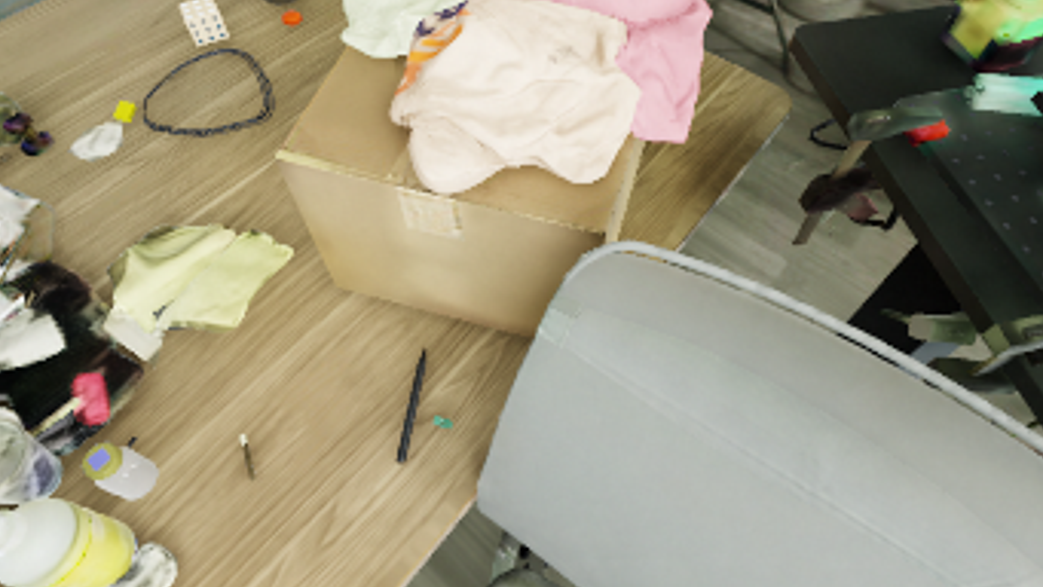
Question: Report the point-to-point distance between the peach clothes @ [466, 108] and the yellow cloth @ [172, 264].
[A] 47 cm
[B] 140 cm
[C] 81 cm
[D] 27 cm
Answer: A

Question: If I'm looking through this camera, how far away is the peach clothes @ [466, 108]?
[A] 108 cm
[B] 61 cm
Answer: B

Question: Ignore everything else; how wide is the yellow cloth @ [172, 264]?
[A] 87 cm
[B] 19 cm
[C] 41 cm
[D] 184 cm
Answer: B

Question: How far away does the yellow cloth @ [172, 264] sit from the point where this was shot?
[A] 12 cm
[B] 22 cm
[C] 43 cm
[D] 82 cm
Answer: D

